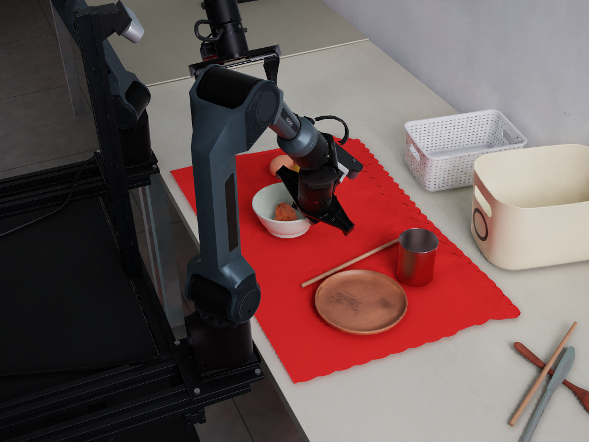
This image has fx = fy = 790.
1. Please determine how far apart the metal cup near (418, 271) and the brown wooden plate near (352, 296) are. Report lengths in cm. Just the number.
12
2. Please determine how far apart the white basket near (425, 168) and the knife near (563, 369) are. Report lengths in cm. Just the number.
51
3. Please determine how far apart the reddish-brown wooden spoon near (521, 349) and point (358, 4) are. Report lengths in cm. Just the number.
124
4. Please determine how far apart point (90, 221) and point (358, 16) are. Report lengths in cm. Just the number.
103
